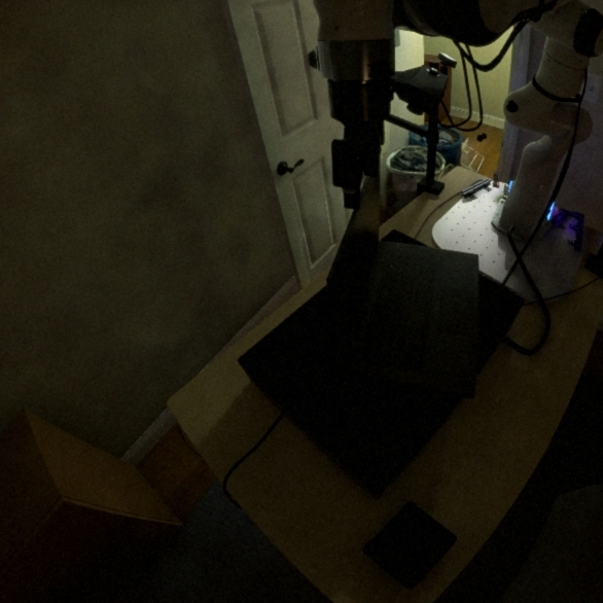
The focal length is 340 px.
**What's nearer the camera in this picture, pixel column 229, row 256 or the laptop at column 434, row 302?**
laptop at column 434, row 302

**Find which of pixel column 286, row 89 and pixel column 63, row 212 lies farther from the camera.**
pixel column 286, row 89

**Estimate the distance from the camera to pixel column 274, row 104. Answer in m. Leave out the unit.**
1.18

**Give the depth of pixel column 120, row 409 relative to the camera. Answer in m. Leave out the unit.**
1.36

